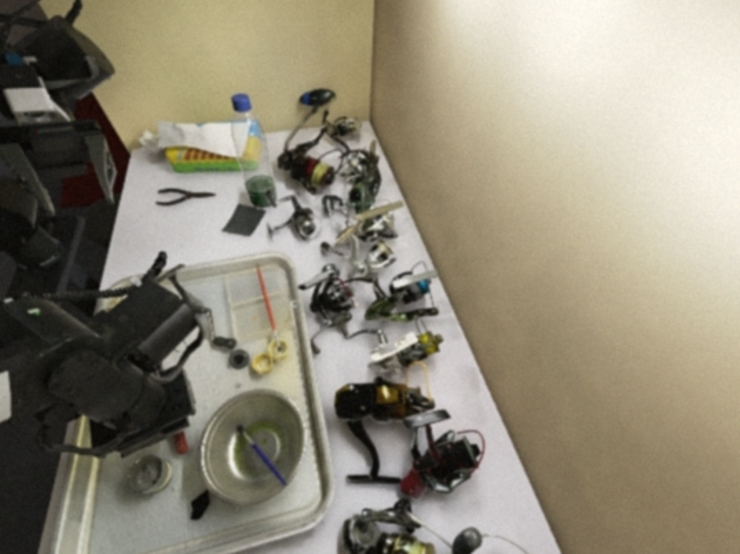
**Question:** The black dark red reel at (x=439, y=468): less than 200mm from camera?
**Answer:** no

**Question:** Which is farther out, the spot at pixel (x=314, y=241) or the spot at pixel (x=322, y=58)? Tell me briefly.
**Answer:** It would be the spot at pixel (x=322, y=58).

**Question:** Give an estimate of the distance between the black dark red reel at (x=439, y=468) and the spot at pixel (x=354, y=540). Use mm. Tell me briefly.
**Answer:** I get 128mm.

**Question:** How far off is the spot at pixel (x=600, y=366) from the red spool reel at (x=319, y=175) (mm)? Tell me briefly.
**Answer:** Roughly 596mm in a straight line.

